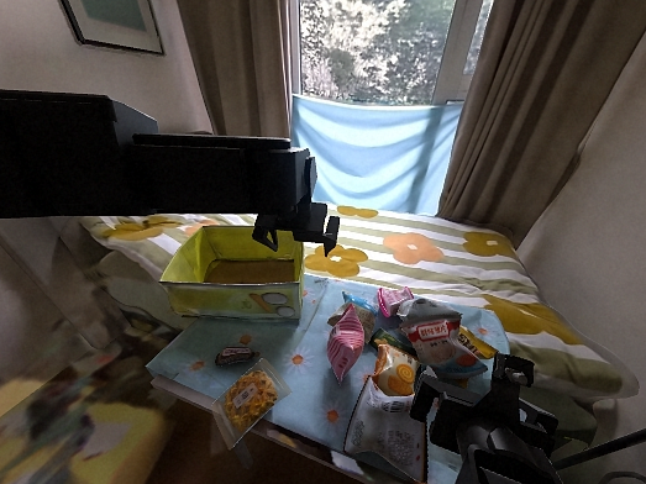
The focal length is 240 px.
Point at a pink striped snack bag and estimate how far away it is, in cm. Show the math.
Position in the image: (337, 352)
Opposite edges: (330, 335), (360, 354)
Apparent size = √((360 − 330)² + (354 − 335)²) = 36 px
True size ≈ 6.6 cm
Distance from the camera = focal length × true size / apparent size = 240 × 6.6 / 36 = 44.0 cm
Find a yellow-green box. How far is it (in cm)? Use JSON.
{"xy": [219, 282], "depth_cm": 68.2}
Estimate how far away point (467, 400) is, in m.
0.269
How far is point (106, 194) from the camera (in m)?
0.222
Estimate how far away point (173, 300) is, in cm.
55.3
